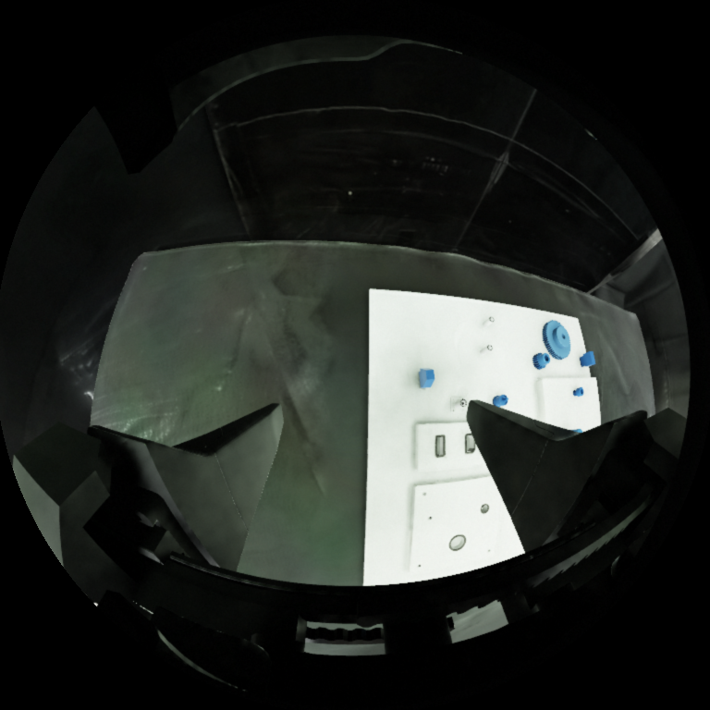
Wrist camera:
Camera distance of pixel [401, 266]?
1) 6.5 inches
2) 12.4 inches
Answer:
2
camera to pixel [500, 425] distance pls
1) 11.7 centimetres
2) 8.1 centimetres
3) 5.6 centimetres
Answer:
2
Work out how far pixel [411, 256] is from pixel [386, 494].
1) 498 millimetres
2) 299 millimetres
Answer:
2
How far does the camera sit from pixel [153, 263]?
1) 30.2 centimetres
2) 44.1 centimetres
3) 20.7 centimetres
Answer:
1
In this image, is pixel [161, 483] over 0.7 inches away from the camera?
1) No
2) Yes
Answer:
2
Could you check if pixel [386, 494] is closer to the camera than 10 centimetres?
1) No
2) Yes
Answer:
1
